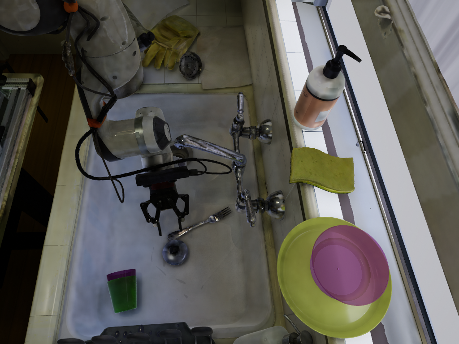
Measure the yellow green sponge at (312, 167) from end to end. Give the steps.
Physical span ~ 11.9 cm
Edge pixels: (290, 163), (354, 177)
Apparent span = sqrt((354 - 290)**2 + (177 - 163)**2) = 66 px
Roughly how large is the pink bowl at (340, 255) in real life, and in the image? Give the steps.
Physical span ~ 11.6 cm
Edge pixels: (335, 299), (365, 232)
Apparent span = sqrt((365 - 335)**2 + (299 - 232)**2) = 73 px
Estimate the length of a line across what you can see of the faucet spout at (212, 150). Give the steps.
Physical span ~ 16.8 cm
Edge pixels: (175, 139), (246, 160)
Apparent span = sqrt((246 - 175)**2 + (160 - 139)**2) = 74 px
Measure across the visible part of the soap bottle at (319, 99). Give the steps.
Physical span ~ 6.5 cm
Edge pixels: (301, 91), (333, 105)
Apparent span = sqrt((333 - 301)**2 + (105 - 91)**2) = 35 px
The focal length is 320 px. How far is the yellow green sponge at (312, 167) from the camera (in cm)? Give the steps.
Distance from the camera = focal length * physical span / apparent span = 320 * 11.9 / 66 = 57.7 cm
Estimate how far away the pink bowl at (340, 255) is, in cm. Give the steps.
Distance from the camera = focal length * physical span / apparent span = 320 * 11.6 / 73 = 50.8 cm
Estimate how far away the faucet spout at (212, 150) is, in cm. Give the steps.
Distance from the camera = focal length * physical span / apparent span = 320 * 16.8 / 74 = 72.6 cm
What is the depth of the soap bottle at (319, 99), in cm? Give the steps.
Distance from the camera = focal length * physical span / apparent span = 320 * 6.5 / 35 = 59.4 cm
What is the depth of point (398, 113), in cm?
40.0
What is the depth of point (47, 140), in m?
1.954
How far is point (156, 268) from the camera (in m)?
0.942
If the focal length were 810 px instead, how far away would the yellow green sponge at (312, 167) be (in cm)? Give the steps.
Distance from the camera = focal length * physical span / apparent span = 810 * 11.9 / 66 = 146.0 cm
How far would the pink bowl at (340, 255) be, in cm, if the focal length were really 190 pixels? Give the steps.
Distance from the camera = focal length * physical span / apparent span = 190 * 11.6 / 73 = 30.2 cm
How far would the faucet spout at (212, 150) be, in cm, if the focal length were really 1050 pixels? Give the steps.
Distance from the camera = focal length * physical span / apparent span = 1050 * 16.8 / 74 = 238.4 cm
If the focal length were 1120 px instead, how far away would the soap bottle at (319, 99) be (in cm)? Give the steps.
Distance from the camera = focal length * physical span / apparent span = 1120 * 6.5 / 35 = 208.0 cm
